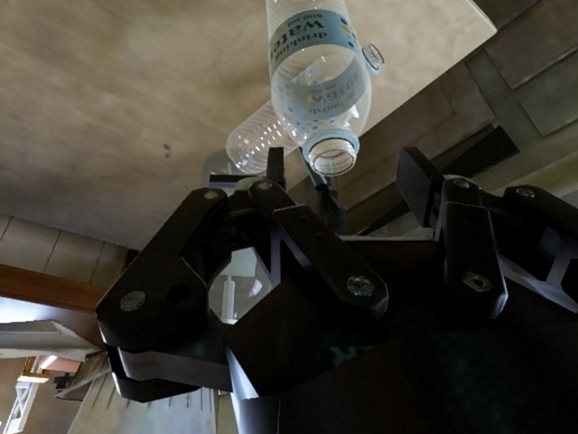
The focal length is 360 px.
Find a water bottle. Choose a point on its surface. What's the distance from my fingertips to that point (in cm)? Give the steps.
Where the fingertips would meet: pixel (339, 163), depth ≈ 17.7 cm
Water bottle: pixel (327, 116), depth ≈ 19.3 cm
Ahead = object depth - fingertip depth = 19.3 - 17.7 = 1.6 cm
Right of the fingertips ≈ -0.4 cm
Down from the fingertips ≈ -2.5 cm
Straight-line distance = sqrt(ahead^2 + right^2 + down^2) = sqrt(1.6^2 + (-0.4)^2 + (-2.5)^2) = 3.0 cm
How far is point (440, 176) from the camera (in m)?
0.139
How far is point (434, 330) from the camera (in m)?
0.074
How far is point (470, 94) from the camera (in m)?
0.769
